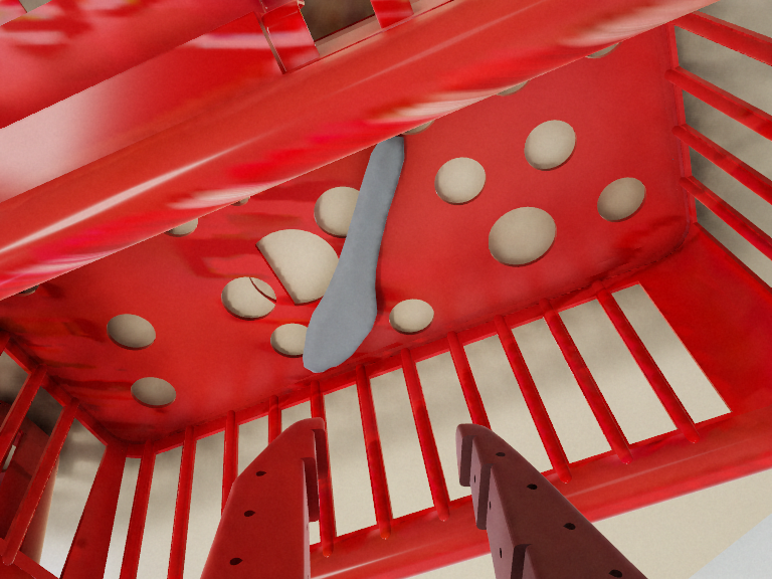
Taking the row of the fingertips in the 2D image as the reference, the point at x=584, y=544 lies below it.
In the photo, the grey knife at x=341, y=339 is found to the left of the gripper.
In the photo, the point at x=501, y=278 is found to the right of the gripper.
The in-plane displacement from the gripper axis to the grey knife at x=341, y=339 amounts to 0.014 meters left and 0.012 meters down.
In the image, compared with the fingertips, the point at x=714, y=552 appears lower.
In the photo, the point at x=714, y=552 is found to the right of the gripper.
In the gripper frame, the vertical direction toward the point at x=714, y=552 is down.
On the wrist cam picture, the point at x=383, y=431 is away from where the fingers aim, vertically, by 0.059 meters down.
